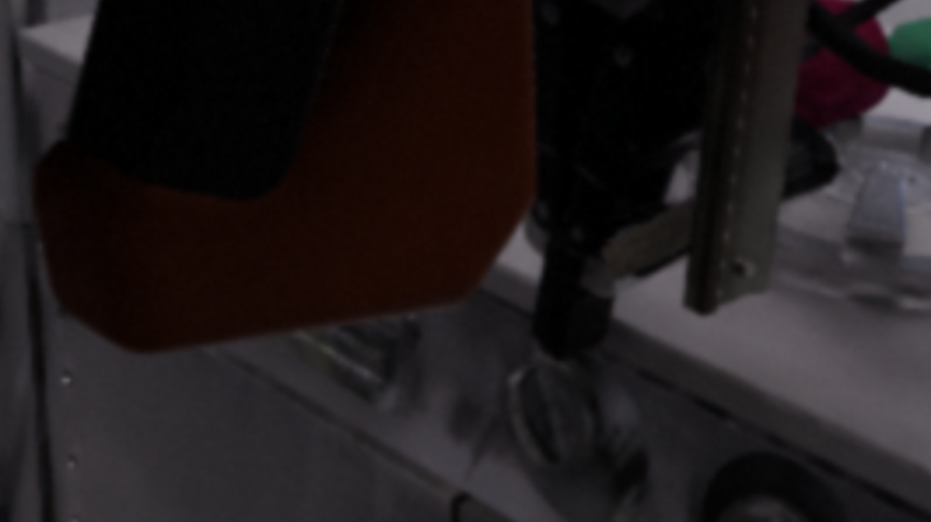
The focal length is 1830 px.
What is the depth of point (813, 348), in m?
0.520
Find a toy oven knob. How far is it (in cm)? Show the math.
Location: (558, 401)
Endpoints: (508, 409), (601, 409)
Span in pixels = 601 − 508 = 93 px
Physical span ≈ 2.8 cm
Distance from the camera = focal length × physical span ÷ span in pixels = 1830 × 2.8 ÷ 93 = 55.1 cm
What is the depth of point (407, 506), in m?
0.619
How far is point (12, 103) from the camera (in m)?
0.707
